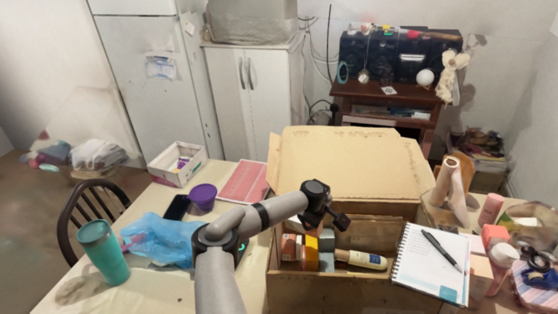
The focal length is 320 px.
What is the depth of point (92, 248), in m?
0.982
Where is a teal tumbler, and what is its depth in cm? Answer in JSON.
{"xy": [109, 251], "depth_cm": 102.0}
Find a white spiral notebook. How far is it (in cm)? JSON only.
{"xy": [413, 257], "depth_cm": 84.3}
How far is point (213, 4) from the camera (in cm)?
218.8
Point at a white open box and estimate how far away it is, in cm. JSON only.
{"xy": [169, 156], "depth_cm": 165.3}
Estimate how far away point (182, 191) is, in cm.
149.4
